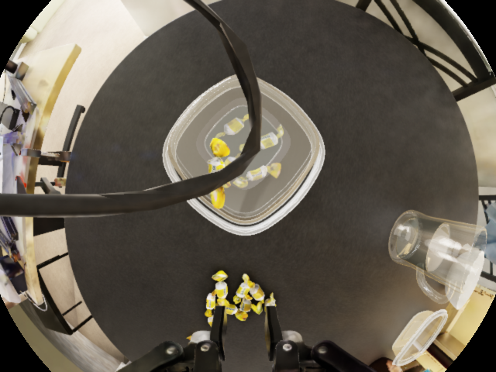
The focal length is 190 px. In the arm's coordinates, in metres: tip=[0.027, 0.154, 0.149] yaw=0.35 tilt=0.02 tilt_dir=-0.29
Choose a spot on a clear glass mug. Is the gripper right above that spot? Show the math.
Clear glass mug: at (426, 236)
Going straight down, the gripper lands at: (245, 257)
Gap right in the image ≈ 0.241 m
Gap up in the image ≈ 0.028 m
Image right, in the arm's axes = (cos(yaw), sin(yaw)) = (cos(0.35), sin(0.35)) = (0.939, 0.343)
Image up, in the arm's axes = (-sin(yaw), cos(yaw)) = (-0.343, 0.939)
Move = gap right × image right + gap up × image up = 0.241 × (0.939, 0.343) + 0.028 × (-0.343, 0.939) = (0.217, 0.109) m
Goal = tip + move = (0.027, 0.154) + (0.217, 0.109) = (0.244, 0.263) m
Length of the move = √(0.217² + 0.109²) = 0.243 m
Lined up (within 0.02 m)? 0.243 ≥ 0.02, so no
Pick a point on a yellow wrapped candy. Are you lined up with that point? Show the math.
Yellow wrapped candy: at (219, 153)
Going straight down, the gripper lands at: (245, 257)
Gap right in the image ≈ -0.023 m
Gap up in the image ≈ 0.123 m
Image right, in the arm's axes = (cos(yaw), sin(yaw)) = (cos(0.35), sin(0.35)) = (0.939, 0.343)
Image up, in the arm's axes = (-sin(yaw), cos(yaw)) = (-0.343, 0.939)
Move = gap right × image right + gap up × image up = -0.023 × (0.939, 0.343) + 0.123 × (-0.343, 0.939) = (-0.064, 0.108) m
Goal = tip + move = (0.027, 0.154) + (-0.064, 0.108) = (-0.037, 0.262) m
Length of the move = √((-0.064)² + 0.108²) = 0.126 m
Lined up (within 0.02 m)? 0.126 ≥ 0.02, so no
